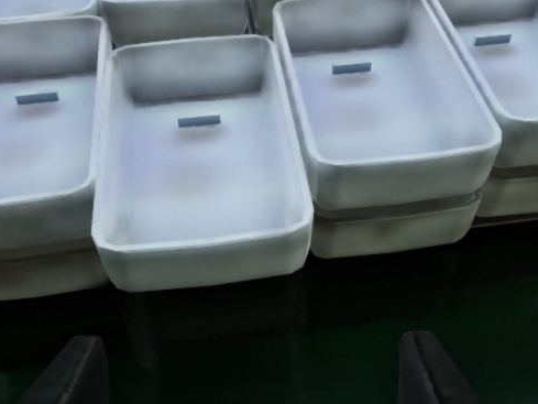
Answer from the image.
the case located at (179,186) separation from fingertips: 41 millimetres.
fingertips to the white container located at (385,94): 74 millimetres.
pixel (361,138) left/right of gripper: Right.
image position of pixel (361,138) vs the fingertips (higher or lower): Higher.
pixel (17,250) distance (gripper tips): 67 millimetres.
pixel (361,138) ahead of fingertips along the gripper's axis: 50 millimetres.
